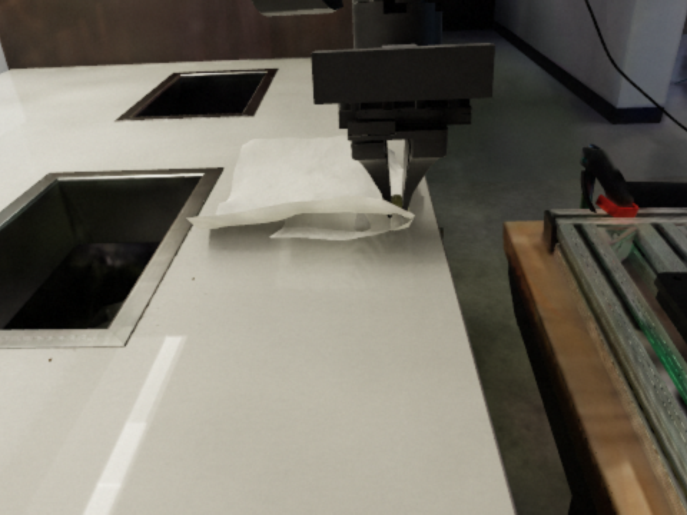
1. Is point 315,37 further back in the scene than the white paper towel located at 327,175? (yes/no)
Yes.
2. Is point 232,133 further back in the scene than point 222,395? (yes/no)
Yes.
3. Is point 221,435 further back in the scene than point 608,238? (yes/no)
No.
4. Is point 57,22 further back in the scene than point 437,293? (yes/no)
Yes.
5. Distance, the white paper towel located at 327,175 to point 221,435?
28.5 centimetres.
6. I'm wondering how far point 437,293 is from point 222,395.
15.4 centimetres.
